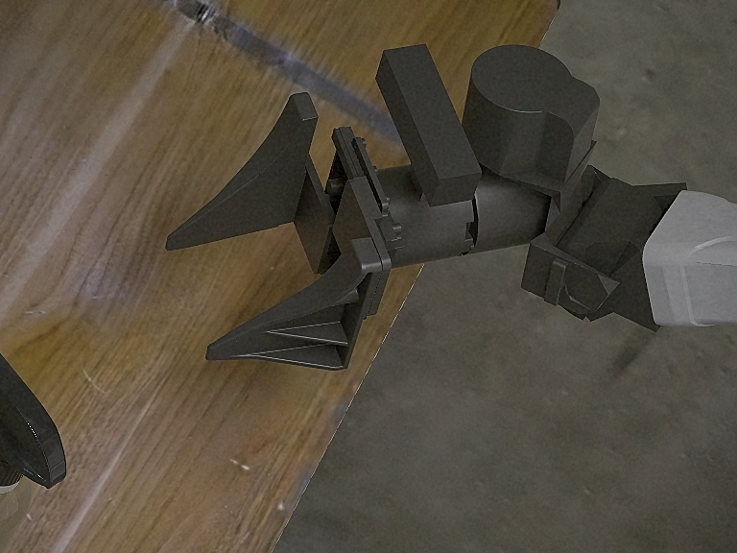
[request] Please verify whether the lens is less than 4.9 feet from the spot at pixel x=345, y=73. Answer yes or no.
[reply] no
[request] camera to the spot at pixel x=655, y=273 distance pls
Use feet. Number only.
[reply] 5.2
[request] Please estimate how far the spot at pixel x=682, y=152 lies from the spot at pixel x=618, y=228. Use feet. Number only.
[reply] 2.0
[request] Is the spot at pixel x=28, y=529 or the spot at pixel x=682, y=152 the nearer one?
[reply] spot at pixel x=28, y=529
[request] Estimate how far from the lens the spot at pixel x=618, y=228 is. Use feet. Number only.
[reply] 5.3
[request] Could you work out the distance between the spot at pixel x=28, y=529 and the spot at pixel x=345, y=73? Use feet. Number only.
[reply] 1.5
